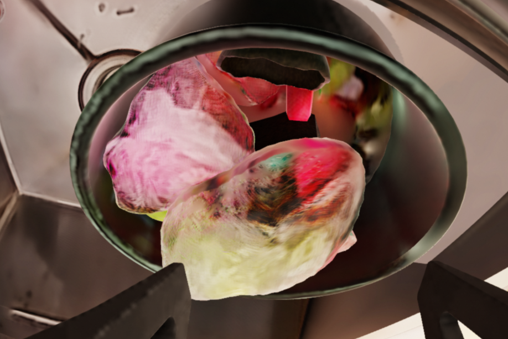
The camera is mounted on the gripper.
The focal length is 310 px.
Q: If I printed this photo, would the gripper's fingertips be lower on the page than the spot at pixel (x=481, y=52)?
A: Yes.
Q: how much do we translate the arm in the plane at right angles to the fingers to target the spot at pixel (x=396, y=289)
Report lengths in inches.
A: Right 6.9 inches, down 10.7 inches.
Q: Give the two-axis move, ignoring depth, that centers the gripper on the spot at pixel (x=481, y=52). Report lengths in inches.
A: Right 2.2 inches, up 2.5 inches.
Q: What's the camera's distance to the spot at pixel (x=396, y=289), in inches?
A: 18.2 inches.
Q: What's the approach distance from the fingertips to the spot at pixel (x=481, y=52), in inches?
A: 1.1 inches.
